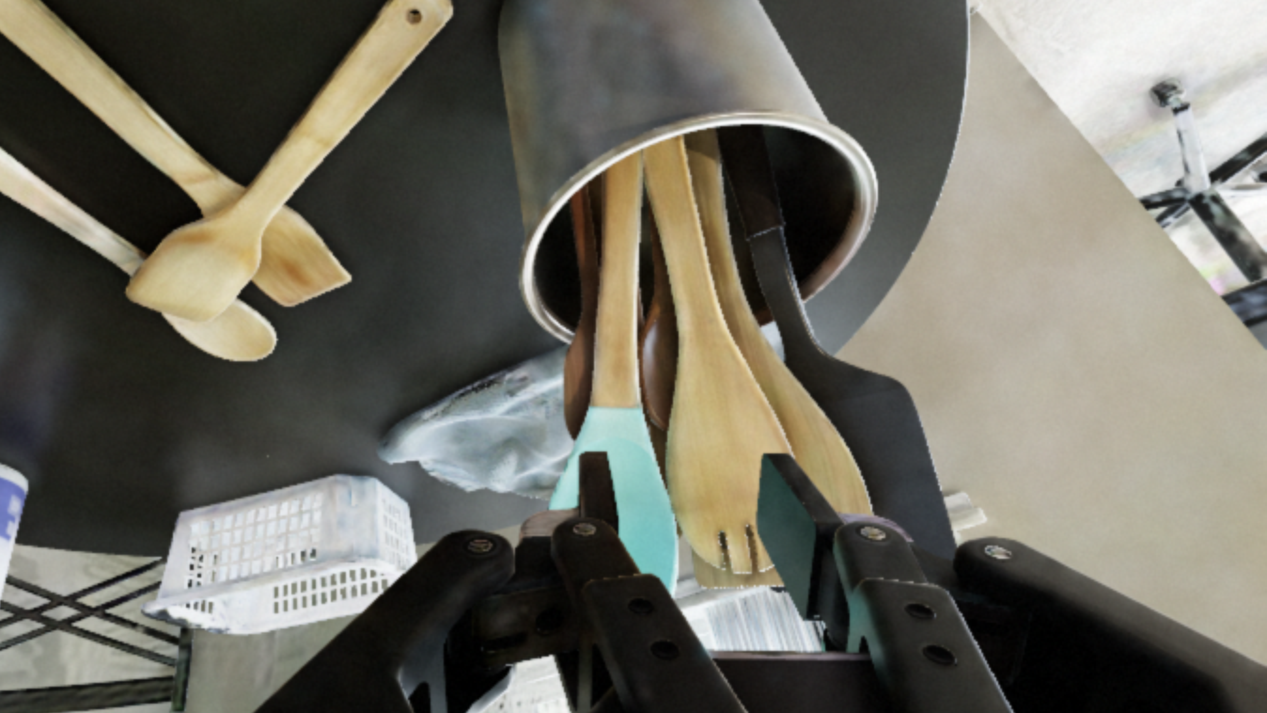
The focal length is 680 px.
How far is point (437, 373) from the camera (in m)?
0.623
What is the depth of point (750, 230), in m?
0.311
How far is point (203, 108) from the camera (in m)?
0.363
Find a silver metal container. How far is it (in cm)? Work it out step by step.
Position in the image: (615, 40)
Endpoints: (511, 137), (806, 85)
Size in the image = √((806 − 511)² + (137 − 85)²) = 300 px
Physical size ≈ 11.8 cm
Depth = focal length × physical size / size in the image = 680 × 11.8 / 300 = 26.7 cm
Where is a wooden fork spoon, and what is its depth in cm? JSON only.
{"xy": [717, 458], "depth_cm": 30.4}
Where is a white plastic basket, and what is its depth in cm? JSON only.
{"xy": [331, 510], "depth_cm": 74.5}
